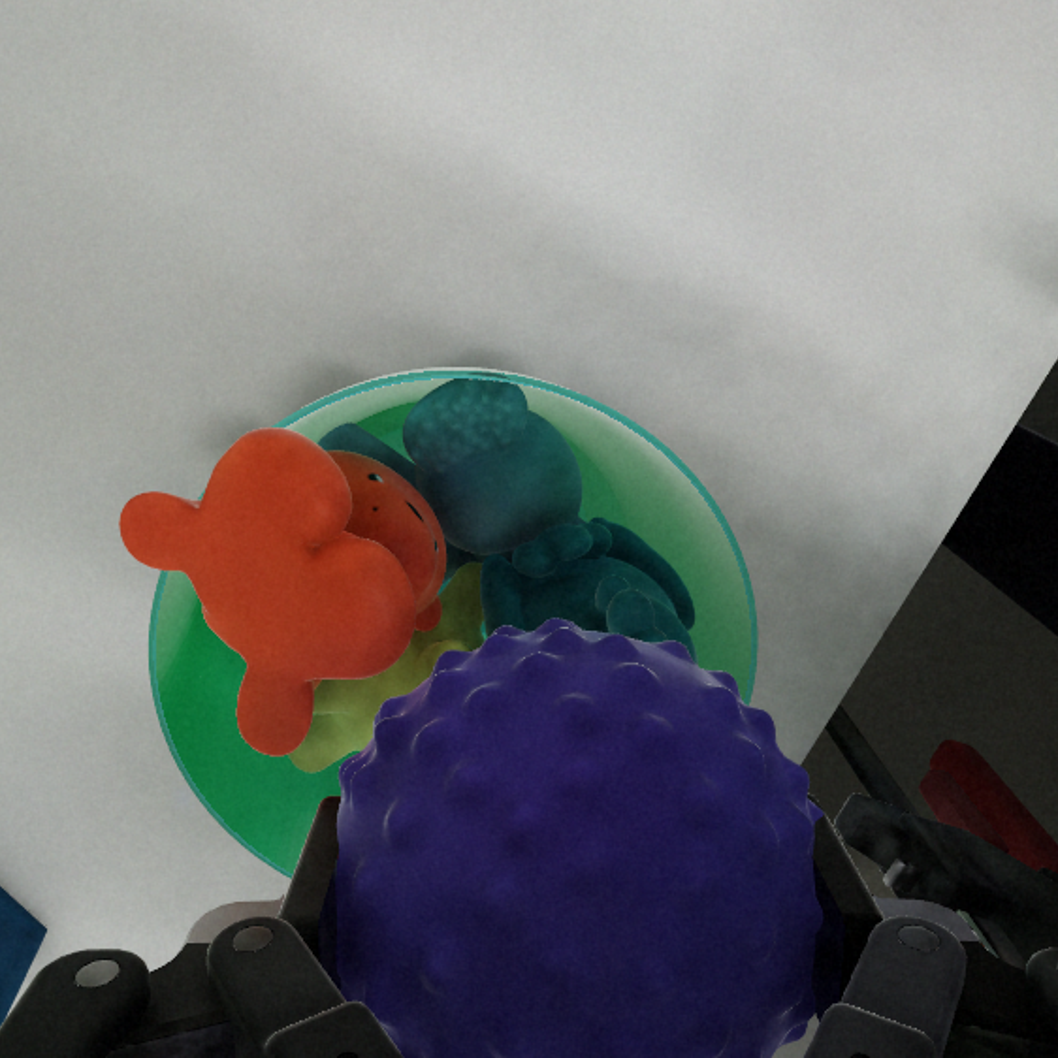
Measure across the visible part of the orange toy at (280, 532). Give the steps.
Actual size: about 5.6 cm
Edges: (229, 448), (370, 677)
Size in pixels = sqrt((370 - 229)^2 + (677 - 448)^2) = 269 px
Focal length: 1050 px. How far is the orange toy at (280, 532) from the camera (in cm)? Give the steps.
Depth = focal length * actual size / size in pixels = 1050 * 5.6 / 269 = 21.9 cm
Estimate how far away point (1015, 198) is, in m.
0.313
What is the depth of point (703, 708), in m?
0.159
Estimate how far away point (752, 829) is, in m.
0.147
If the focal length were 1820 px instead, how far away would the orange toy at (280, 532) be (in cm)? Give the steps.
Depth = focal length * actual size / size in pixels = 1820 * 5.6 / 269 = 37.9 cm
